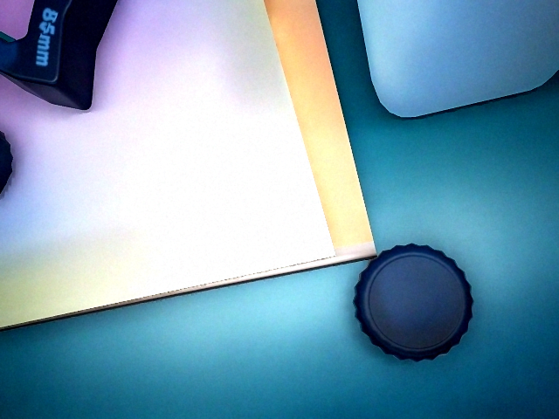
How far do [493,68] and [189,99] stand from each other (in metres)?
0.087

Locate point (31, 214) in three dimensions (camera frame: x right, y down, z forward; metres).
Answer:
(-0.075, 0.001, 0.173)

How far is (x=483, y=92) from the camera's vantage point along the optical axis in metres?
0.166

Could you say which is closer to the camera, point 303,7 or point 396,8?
point 396,8

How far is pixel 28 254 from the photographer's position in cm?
17.1

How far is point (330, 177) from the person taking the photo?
17.3 centimetres

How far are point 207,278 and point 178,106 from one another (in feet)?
0.174

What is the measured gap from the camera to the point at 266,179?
16.9 cm

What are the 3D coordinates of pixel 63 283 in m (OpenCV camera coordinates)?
(-0.063, 0.022, 0.168)

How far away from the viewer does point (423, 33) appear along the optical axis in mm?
127

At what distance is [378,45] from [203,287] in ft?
0.276

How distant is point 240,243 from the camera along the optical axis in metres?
0.167

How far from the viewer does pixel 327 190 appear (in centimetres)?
17.2

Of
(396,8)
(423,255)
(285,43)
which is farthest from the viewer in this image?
(285,43)

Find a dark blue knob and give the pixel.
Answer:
[432, 294]

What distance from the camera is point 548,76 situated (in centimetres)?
16.7

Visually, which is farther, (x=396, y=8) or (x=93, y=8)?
(x=93, y=8)

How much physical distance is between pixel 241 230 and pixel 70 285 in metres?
0.053
